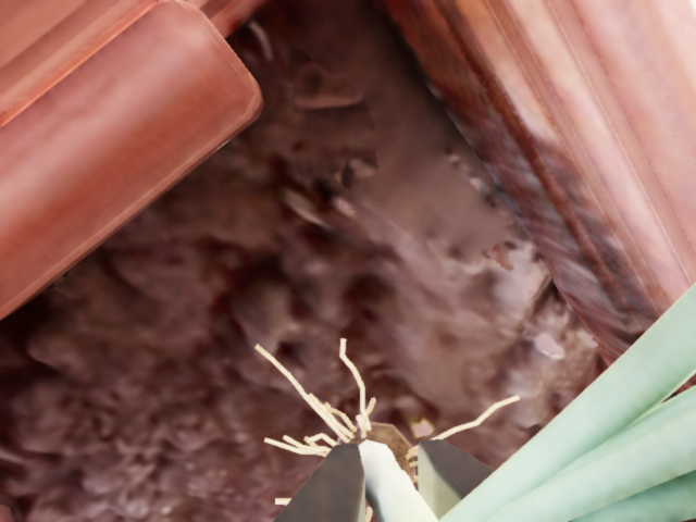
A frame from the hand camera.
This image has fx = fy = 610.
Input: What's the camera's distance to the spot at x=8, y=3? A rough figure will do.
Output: 0.07 metres.
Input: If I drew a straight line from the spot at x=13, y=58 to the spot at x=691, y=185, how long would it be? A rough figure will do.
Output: 0.11 metres.
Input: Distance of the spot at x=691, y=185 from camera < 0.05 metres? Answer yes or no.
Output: No.
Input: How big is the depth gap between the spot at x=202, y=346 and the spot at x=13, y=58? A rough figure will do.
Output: 0.08 metres.
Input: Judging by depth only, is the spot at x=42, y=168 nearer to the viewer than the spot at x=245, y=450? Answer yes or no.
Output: Yes.
